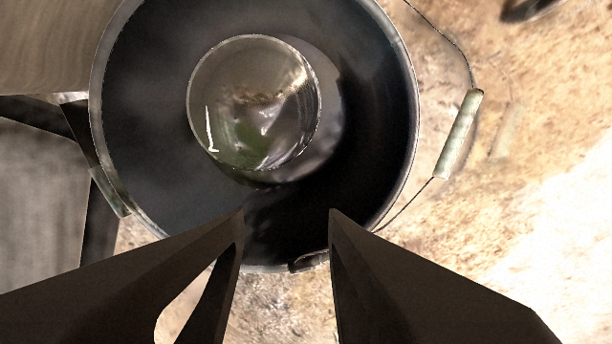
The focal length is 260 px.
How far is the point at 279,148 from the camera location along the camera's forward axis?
391 millimetres

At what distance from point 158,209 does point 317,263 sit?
177mm

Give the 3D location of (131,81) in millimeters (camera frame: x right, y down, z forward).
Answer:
(-166, -86, 250)

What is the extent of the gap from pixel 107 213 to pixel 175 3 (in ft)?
1.09

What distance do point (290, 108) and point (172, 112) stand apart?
5.99 inches

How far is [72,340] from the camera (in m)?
0.03

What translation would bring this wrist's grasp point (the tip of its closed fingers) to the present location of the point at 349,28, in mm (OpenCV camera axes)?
(50, -159, 142)

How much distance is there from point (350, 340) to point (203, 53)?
348mm

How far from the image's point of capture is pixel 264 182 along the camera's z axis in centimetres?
41.2

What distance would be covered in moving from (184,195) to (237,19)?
0.21 m

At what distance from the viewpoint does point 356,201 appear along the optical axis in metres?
0.31

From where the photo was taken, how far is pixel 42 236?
0.31 metres

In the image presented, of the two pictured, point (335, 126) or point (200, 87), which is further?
point (335, 126)

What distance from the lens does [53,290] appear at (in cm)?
4.0

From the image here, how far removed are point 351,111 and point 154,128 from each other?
0.26 m

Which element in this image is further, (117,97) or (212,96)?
(212,96)

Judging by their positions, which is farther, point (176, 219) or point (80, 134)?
point (176, 219)

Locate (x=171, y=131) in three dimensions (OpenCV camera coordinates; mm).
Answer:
(-168, -51, 328)

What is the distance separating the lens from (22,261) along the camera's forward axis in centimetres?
31.1

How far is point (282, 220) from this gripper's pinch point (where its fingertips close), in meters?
0.25

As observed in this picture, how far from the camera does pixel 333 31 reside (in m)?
0.28

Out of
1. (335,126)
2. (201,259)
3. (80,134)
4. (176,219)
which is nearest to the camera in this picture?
(201,259)

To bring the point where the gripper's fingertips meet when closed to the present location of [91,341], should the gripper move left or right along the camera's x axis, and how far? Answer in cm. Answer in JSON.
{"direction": "left", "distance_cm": 2.1}

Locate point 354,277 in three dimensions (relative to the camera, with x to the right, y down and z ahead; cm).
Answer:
(1.1, 2.4, 6.1)

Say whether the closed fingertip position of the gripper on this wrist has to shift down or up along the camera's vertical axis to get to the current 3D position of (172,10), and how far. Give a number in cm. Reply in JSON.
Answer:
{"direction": "up", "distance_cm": 16.4}

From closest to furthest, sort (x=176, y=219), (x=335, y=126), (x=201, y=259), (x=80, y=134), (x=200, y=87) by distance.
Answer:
(x=201, y=259), (x=80, y=134), (x=176, y=219), (x=200, y=87), (x=335, y=126)

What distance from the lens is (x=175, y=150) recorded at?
0.33 meters
